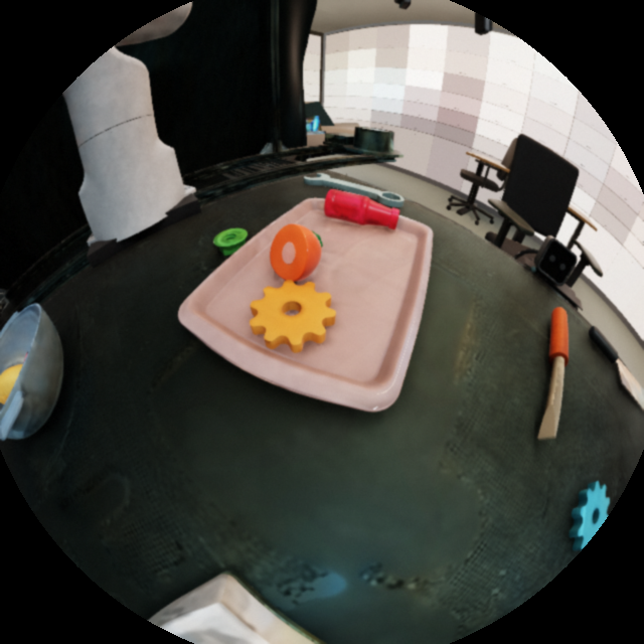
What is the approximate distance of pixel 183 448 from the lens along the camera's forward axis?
98mm

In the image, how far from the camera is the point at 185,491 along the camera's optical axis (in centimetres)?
8.3

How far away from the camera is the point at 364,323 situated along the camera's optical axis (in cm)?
15.0

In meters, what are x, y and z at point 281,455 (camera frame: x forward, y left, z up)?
(0.101, 0.020, -0.064)

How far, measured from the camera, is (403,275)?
0.183 meters

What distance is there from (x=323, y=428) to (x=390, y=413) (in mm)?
36

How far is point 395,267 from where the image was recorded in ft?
0.622

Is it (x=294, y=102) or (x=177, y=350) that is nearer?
(x=177, y=350)

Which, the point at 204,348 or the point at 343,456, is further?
the point at 204,348

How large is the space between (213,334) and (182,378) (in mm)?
35

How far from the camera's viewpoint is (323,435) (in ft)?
0.357

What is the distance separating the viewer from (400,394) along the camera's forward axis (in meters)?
0.123

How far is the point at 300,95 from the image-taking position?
0.433m

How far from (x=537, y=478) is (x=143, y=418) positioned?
0.796ft

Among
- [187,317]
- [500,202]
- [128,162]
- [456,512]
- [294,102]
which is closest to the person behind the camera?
[456,512]

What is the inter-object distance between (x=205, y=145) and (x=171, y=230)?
326mm

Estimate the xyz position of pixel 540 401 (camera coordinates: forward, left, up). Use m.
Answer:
(0.113, -0.157, -0.057)

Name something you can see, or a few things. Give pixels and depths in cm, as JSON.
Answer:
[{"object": "wrench", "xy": [371, 191], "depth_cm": 29.3}, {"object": "yellow gear", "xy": [310, 300], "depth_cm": 14.9}, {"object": "orange toy", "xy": [295, 256], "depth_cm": 15.3}, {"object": "red toy", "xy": [361, 215], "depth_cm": 22.0}, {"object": "office chair", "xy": [540, 180], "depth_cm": 64.5}]
